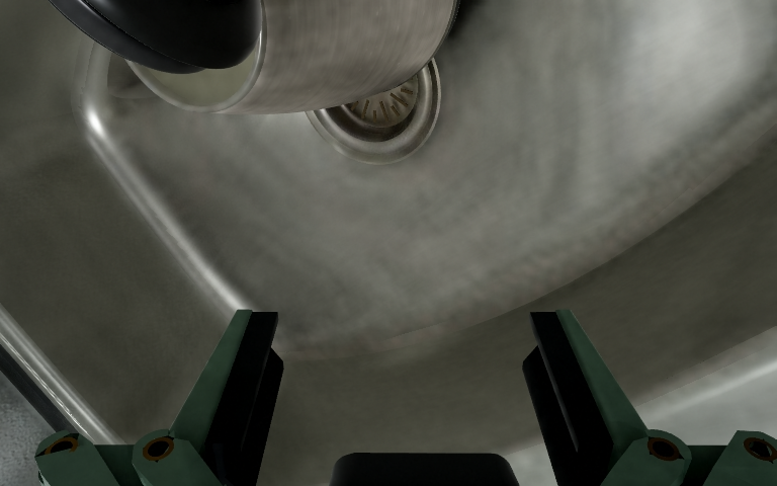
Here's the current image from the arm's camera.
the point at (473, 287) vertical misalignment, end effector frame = down by 0.15 m
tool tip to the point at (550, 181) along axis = 0.23 m
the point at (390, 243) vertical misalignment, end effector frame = down by 0.13 m
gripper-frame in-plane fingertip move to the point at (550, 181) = right by 0.11 m, down by 0.05 m
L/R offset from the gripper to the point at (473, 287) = right by 0.06 m
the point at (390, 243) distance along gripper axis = 0.29 m
